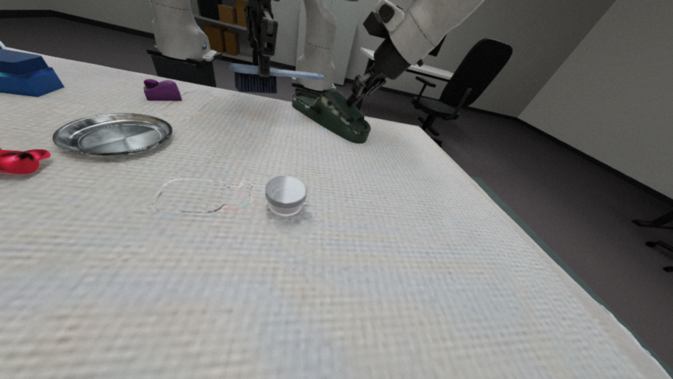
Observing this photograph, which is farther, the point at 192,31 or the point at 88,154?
the point at 192,31

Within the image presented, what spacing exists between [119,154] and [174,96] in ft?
0.834

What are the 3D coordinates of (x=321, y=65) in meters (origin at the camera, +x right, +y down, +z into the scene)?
(-0.058, -0.467, 0.736)

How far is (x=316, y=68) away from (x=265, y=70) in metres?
0.397

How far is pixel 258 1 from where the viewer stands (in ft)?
1.088

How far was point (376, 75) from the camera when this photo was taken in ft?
1.403

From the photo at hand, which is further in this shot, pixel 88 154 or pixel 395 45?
pixel 395 45

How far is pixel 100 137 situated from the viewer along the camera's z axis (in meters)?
0.330

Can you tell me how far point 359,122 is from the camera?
57.7cm

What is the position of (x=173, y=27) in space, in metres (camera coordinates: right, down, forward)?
(-0.541, -0.537, 0.648)

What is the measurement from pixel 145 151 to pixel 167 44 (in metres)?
0.612

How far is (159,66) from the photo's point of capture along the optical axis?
70.6 centimetres

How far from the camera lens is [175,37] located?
2.178 ft

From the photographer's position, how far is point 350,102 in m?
0.510

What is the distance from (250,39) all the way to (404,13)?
0.307m

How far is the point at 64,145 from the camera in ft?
0.950
